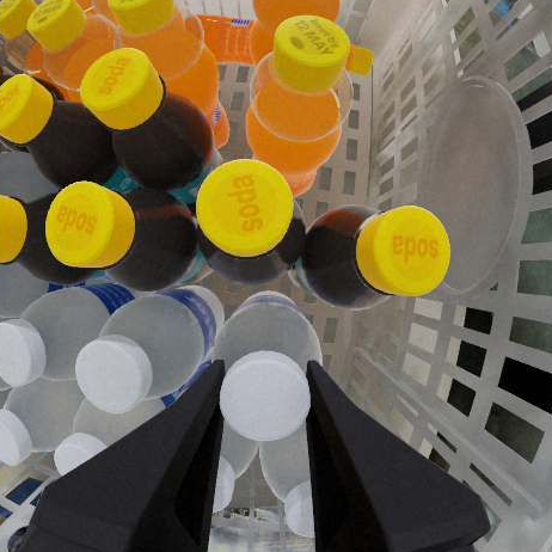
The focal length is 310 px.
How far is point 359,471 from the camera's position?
0.151 ft

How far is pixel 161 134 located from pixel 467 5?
0.583 ft

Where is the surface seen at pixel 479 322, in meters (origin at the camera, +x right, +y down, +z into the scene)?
(0.463, 0.102, 0.596)

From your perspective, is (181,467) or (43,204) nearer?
(181,467)

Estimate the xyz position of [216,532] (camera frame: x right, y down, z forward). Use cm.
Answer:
(-5.6, 26.1, 23.7)

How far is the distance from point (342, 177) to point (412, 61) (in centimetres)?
12.1

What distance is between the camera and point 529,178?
0.266 feet

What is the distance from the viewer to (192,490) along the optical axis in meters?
0.08

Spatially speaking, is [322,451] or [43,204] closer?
[322,451]

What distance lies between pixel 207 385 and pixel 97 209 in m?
0.06

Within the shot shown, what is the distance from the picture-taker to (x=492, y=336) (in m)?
0.10

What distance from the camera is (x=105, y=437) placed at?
0.12 metres

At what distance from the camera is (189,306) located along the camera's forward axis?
0.17m

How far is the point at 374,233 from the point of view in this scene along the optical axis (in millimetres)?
88

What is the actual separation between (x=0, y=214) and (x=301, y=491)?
163mm

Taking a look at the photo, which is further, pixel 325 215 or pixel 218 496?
pixel 325 215

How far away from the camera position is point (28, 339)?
0.325 feet

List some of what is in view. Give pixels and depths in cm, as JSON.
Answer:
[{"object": "white drink crate", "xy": [467, 198], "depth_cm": 12.4}, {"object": "orange bottle", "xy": [299, 128], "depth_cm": 12.2}]
